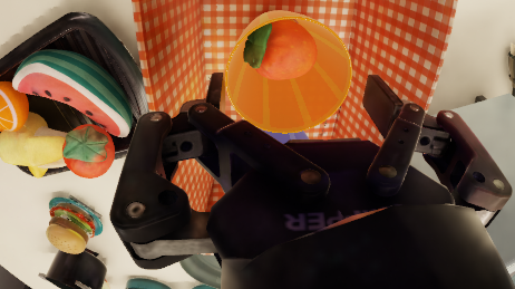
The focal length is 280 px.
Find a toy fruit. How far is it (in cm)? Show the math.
Pixel: (280, 39)
Opposite edges: (244, 61), (314, 41)
Span in pixels = √((314 − 244)² + (61 − 41)²) = 73 px
True span ≈ 5.2 cm
Distance = focal length × true span / span in pixels = 280 × 5.2 / 73 = 19.9 cm
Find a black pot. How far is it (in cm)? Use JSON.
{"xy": [85, 280], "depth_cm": 38.0}
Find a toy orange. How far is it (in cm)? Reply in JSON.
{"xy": [7, 105], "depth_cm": 20.5}
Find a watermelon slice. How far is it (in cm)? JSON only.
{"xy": [88, 86], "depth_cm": 21.5}
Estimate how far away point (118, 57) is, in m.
0.21
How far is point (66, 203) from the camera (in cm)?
34.9
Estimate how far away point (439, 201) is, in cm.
7.4
